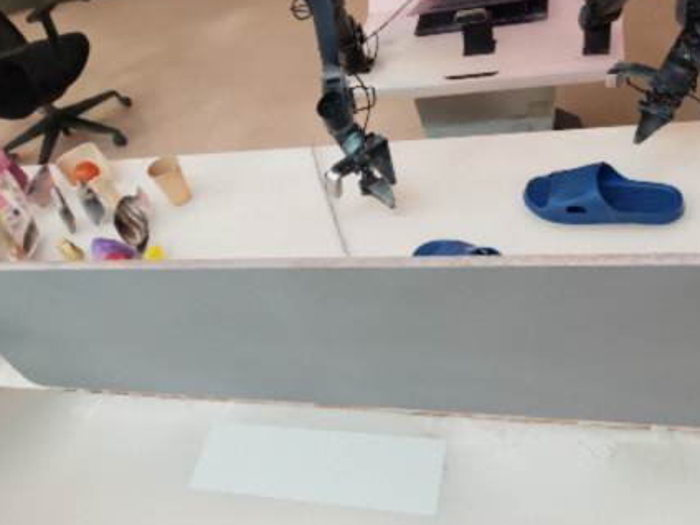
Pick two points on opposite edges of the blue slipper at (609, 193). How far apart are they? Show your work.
Actual span ~ 27.5 cm
Opposite edges: (523, 193), (681, 193)
Apparent span = 681 - 523 = 158 px
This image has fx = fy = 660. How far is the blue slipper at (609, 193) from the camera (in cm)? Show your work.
Distance = focal length * actual span / apparent span = 660 * 27.5 / 158 = 114.9 cm
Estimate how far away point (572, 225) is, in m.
1.219
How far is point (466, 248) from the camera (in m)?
1.147
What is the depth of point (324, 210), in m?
1.416
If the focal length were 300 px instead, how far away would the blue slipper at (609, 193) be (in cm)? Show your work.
Distance = focal length * actual span / apparent span = 300 * 27.5 / 158 = 52.2 cm
